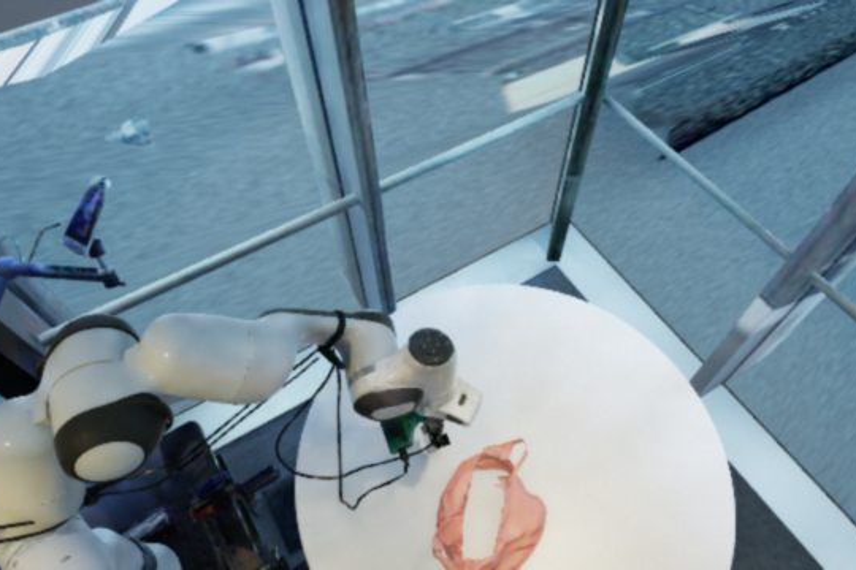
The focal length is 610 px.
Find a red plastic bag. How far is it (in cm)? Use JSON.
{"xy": [528, 516], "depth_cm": 118.4}
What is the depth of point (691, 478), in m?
1.28
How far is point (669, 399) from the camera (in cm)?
138.0
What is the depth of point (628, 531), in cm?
122.2
